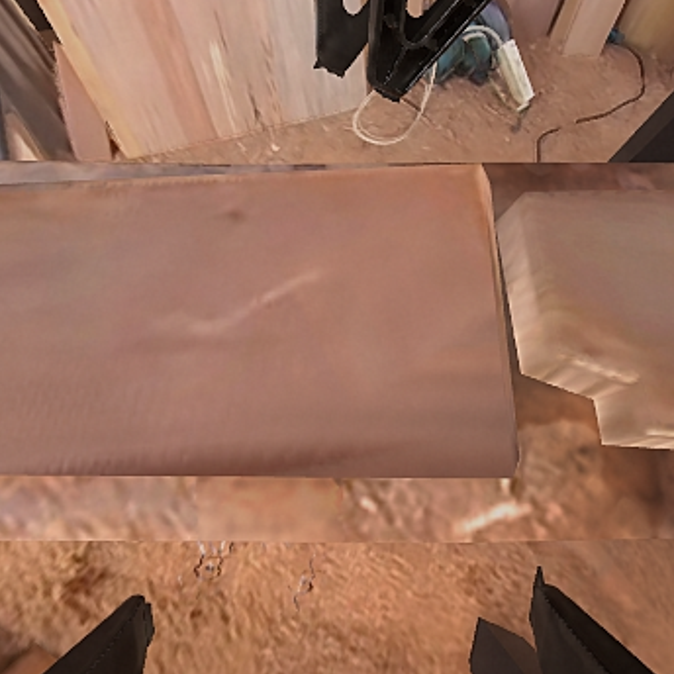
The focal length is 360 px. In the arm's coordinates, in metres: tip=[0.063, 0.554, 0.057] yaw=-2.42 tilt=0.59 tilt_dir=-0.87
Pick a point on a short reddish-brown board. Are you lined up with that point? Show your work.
Short reddish-brown board: at (308, 345)
Going straight down, the gripper lands at: (343, 539)
Error right in the picture ≈ -0.014 m
Error up in the picture ≈ 0.071 m
Picture right, in the arm's axes = (cos(yaw), sin(yaw)) = (cos(-2.42), sin(-2.42)) = (-0.751, -0.661)
Picture up, in the arm's axes = (-sin(yaw), cos(yaw)) = (0.661, -0.751)
Move = error right × picture right + error up × picture up = -0.014 × (-0.751, -0.661) + 0.071 × (0.661, -0.751) = (0.057, -0.044) m
Target = tip + move = (0.063, 0.554) + (0.057, -0.044) = (0.120, 0.510) m
Length of the move = √(0.057² + (-0.044)²) = 0.072 m
Lined up (within 0.02 m)? 0.072 ≥ 0.02, so no
